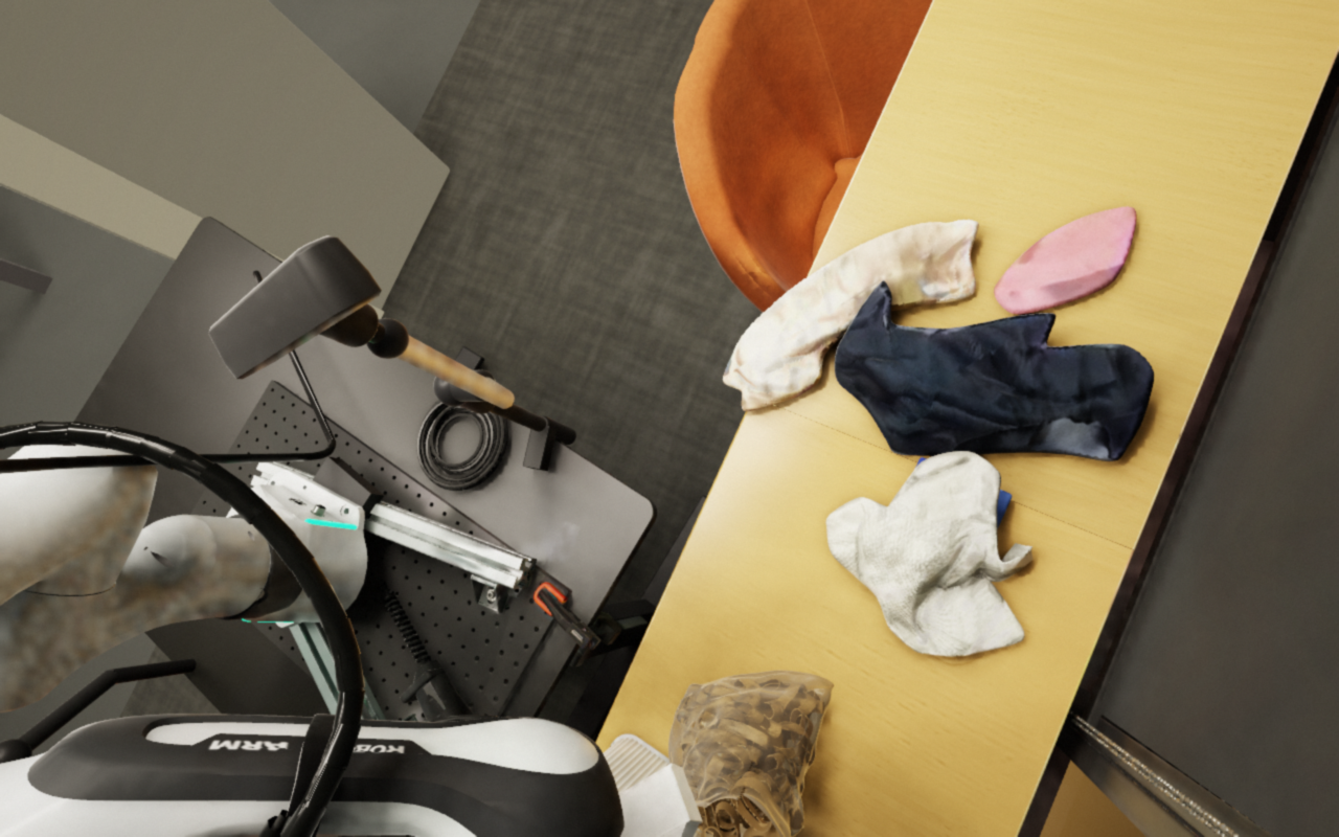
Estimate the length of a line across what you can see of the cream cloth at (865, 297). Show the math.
Real size: about 35.5 cm
Opposite edges: (723, 381), (976, 233)
Apparent size = sqrt((976 - 723)^2 + (381 - 233)^2) = 293 px
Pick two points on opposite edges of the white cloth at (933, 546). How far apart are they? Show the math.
Real size: about 19.8 cm
Opposite edges: (901, 487), (990, 650)
Apparent size = sqrt((990 - 901)^2 + (650 - 487)^2) = 186 px
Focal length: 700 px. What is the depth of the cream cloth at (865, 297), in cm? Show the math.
Distance = focal length * real size / apparent size = 700 * 35.5 / 293 = 84.8 cm
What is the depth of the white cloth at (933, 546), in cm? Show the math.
Distance = focal length * real size / apparent size = 700 * 19.8 / 186 = 74.5 cm
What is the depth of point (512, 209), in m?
1.990
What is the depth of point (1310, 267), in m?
0.740
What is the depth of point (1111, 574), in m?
0.755
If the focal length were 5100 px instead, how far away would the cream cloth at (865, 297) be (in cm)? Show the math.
Distance = focal length * real size / apparent size = 5100 * 35.5 / 293 = 617.9 cm
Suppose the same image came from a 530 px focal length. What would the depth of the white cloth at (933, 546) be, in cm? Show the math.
Distance = focal length * real size / apparent size = 530 * 19.8 / 186 = 56.4 cm
